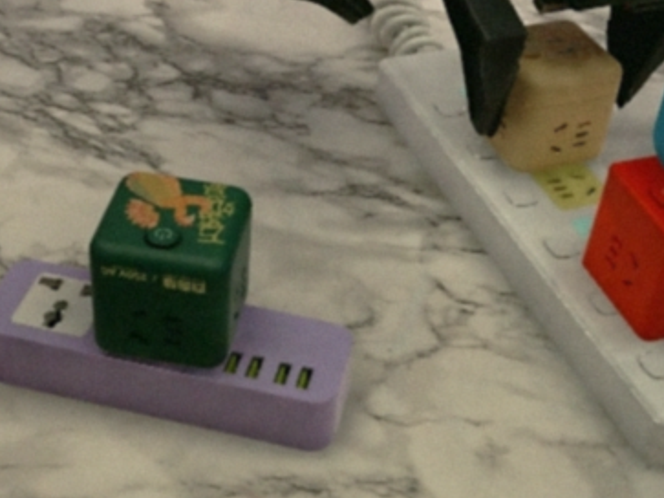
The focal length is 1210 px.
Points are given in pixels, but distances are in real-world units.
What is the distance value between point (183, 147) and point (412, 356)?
0.20m

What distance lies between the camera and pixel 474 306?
60.0cm

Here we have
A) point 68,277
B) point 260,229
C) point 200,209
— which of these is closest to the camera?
point 200,209

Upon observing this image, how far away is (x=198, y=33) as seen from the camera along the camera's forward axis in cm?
77.9

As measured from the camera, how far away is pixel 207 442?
521mm

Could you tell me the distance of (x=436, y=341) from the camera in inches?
22.79

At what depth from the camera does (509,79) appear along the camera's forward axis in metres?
0.58

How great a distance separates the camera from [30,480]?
49.8 centimetres

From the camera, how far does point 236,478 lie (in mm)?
507

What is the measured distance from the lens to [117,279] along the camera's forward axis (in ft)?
1.58

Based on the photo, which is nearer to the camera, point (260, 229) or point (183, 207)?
point (183, 207)

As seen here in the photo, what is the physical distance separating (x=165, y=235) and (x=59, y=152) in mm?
213

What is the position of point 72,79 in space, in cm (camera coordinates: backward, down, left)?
(-72.6, -10.1, 15.6)

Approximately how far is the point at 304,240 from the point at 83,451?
0.17 metres

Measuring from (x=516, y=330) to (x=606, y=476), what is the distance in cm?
9.3

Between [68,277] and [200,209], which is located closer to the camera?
[200,209]

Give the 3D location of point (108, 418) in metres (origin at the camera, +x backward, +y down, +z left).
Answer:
(-0.527, 0.073, 0.096)
